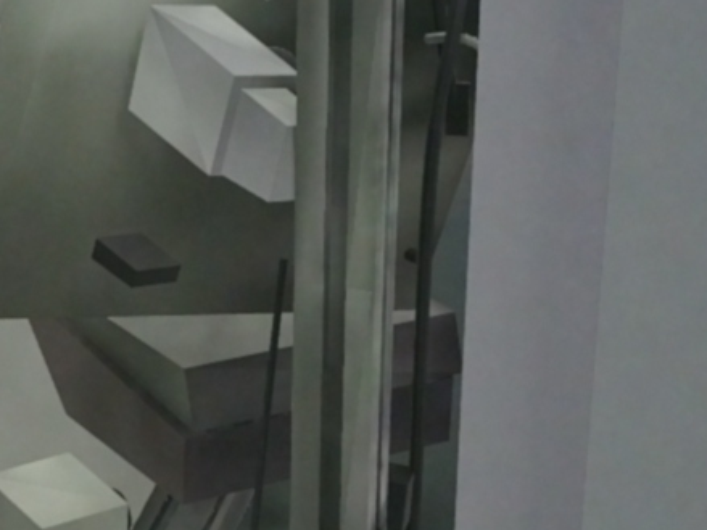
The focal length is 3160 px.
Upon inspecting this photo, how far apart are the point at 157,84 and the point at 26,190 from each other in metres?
0.067

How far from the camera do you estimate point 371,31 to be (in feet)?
3.438

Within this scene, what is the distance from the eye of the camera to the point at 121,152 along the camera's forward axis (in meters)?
1.164

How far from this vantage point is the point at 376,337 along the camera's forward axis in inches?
43.88

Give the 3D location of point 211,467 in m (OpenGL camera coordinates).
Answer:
(-0.058, -0.083, -1.285)

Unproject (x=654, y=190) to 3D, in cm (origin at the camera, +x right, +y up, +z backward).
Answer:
(9.2, 2.2, -97.0)

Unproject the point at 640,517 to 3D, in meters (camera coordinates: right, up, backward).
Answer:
(0.093, -0.083, -1.035)

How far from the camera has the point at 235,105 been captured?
3.590ft

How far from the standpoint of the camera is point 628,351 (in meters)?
1.002

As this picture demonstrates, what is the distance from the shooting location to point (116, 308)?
1.201 metres

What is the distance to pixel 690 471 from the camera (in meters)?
1.020

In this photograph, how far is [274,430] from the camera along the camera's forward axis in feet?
4.250

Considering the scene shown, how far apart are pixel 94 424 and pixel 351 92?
0.325 m

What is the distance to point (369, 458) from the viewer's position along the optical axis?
114.0 centimetres
